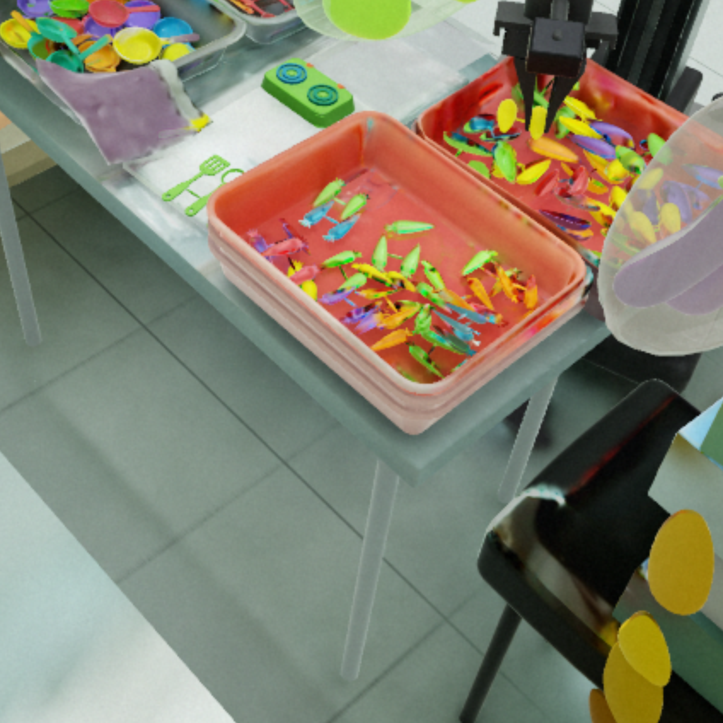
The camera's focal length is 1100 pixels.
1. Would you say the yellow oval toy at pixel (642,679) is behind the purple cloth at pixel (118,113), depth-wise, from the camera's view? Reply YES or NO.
NO.
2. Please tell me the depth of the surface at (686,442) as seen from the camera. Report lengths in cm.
70.5 cm.
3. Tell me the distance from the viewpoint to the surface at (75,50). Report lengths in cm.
106.6 cm.
